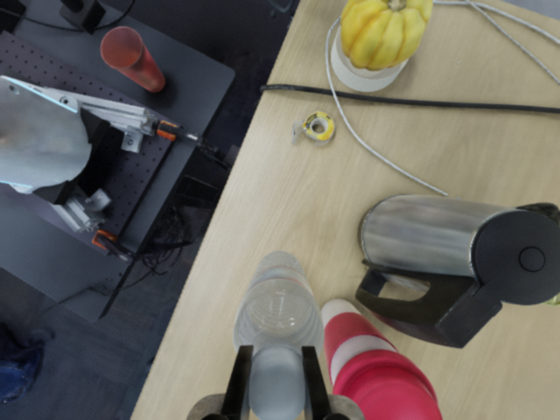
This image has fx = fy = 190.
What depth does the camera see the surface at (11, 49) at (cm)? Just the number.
41.4
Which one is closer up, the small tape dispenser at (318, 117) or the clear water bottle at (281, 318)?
clear water bottle
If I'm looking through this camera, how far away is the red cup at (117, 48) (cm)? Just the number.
35.0
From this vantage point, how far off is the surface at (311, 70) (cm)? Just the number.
35.8
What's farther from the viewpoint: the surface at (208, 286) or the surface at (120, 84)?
surface at (120, 84)
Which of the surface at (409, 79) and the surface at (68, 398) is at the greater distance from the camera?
surface at (68, 398)
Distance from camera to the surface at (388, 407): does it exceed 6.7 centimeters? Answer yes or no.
Yes
